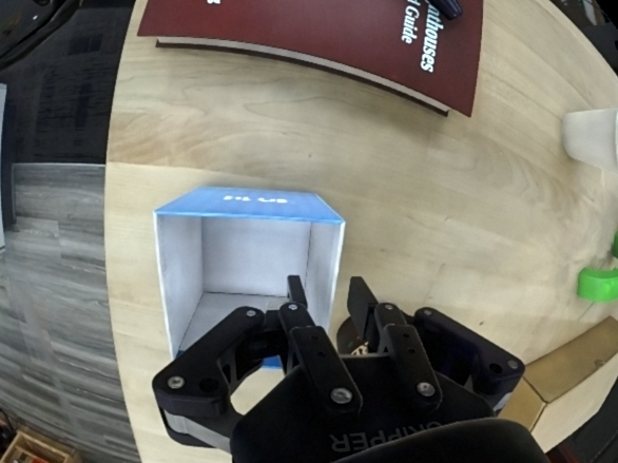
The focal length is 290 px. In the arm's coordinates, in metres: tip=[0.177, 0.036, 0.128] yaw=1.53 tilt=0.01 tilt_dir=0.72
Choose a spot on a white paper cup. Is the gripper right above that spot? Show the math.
White paper cup: pixel (576, 148)
Spot straight below the gripper: (309, 253)
Gap right in the image ~ 0.295 m
Gap up in the image ~ 0.141 m
Image right, in the arm's axes = (cos(yaw), sin(yaw)) = (cos(1.53), sin(1.53)) = (0.041, 0.999)
Image up, in the arm's axes = (-sin(yaw), cos(yaw)) = (-0.999, 0.041)
Move = gap right * image right + gap up * image up = 0.295 * (0.041, 0.999) + 0.141 * (-0.999, 0.041) = (-0.129, 0.300) m
Target = tip + move = (0.177, 0.036) + (-0.129, 0.300) = (0.048, 0.336) m
Length of the move = sqrt((-0.129)**2 + 0.300**2) = 0.327 m
Lined up (within 0.02 m)? 0.327 >= 0.02, so no
